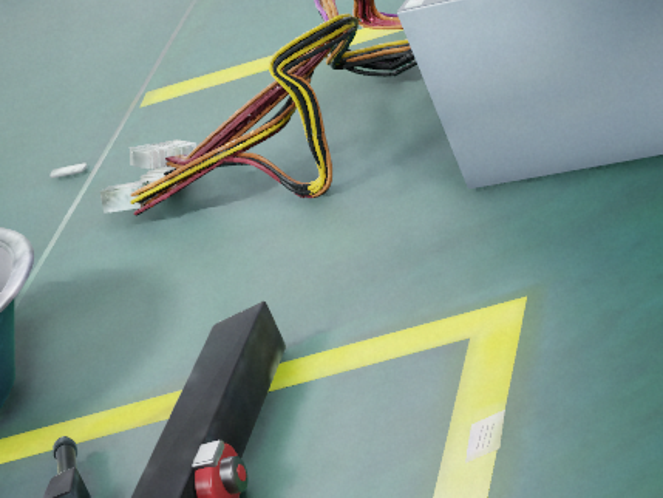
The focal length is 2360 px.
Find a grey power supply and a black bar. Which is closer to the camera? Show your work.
Grey power supply: at (597, 65), depth ~ 96.1 cm
Black bar: at (226, 421), depth ~ 85.6 cm
Comparison: 85.6 < 96.1
Closer to the camera: black bar
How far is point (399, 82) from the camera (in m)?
1.16
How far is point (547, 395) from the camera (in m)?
0.83
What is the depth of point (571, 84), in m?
0.97
